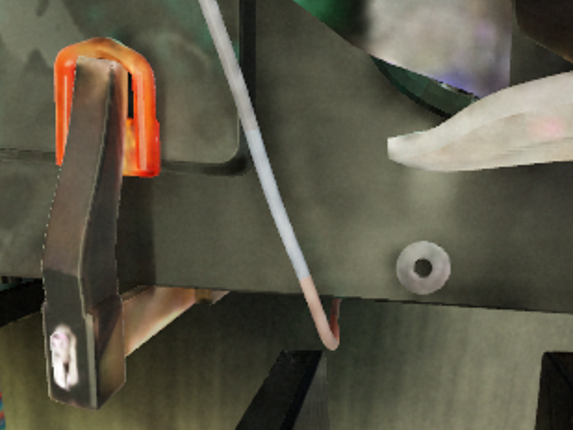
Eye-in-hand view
how far away is pixel (x=453, y=0) from the camera in this shot
Tell me briefly.
0.075 m, roughly.
the depth at pixel (x=195, y=221)? Tell me briefly.
Approximately 0.201 m.
In this picture, how far from the camera is the washer located at (x=421, y=286)? Tell me briefly.
Looks like 0.183 m.
If you measured straight from pixel (x=240, y=21) to the washer located at (x=421, y=286) with a ruler, what would you get? Tell me briefly.
The distance is about 0.103 m.
How far apart, point to point, are pixel (x=410, y=260) and pixel (x=453, y=0)? Tell me briefly.
My estimate is 0.120 m.
the depth at pixel (x=390, y=269)? Tell me briefly.
Roughly 0.187 m.
Estimate the distance that separates pixel (x=197, y=88) and pixel (x=390, y=269). Tell me briefly.
I get 0.086 m.
